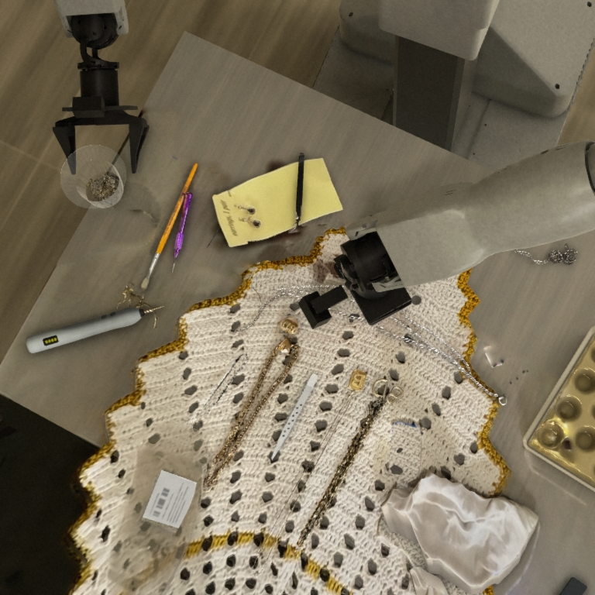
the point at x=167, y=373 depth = 1.9 m
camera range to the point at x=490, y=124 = 2.5 m
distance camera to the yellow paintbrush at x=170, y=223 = 1.9 m
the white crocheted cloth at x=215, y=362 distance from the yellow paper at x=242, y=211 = 0.2 m
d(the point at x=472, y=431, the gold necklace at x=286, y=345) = 0.3 m
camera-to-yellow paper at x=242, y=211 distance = 1.9 m
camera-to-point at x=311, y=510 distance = 1.8 m
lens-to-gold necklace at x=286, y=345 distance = 1.9 m
